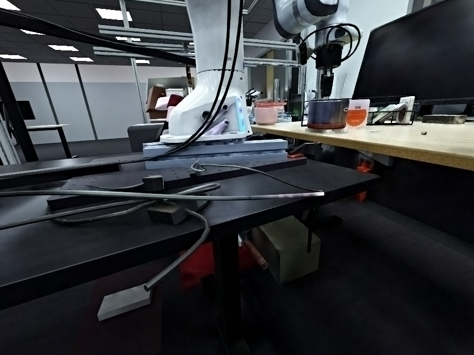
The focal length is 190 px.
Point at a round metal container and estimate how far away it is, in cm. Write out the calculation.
Position in the image: (330, 112)
Endpoints: (328, 98), (328, 129)
Size in pixels = 129 − 98 = 31 px
Physical size ≈ 8.5 cm
Distance = focal length × physical size / size in pixels = 190 × 8.5 / 31 = 52.1 cm
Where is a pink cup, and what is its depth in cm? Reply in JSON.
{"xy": [264, 116], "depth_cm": 97.5}
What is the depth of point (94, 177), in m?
0.336
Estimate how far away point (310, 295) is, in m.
0.888
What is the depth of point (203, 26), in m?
0.372
